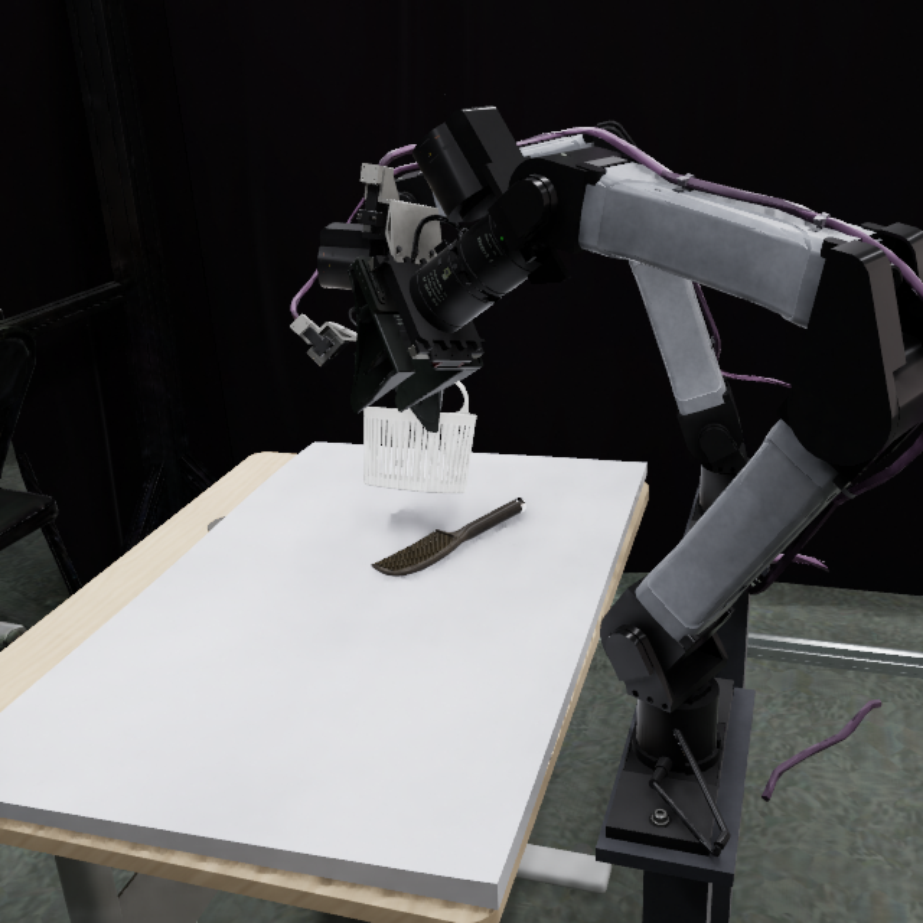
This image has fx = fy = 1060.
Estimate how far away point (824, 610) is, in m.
2.251
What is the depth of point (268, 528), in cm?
130.6
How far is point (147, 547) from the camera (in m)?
1.324
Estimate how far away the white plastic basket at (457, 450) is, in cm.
127.4
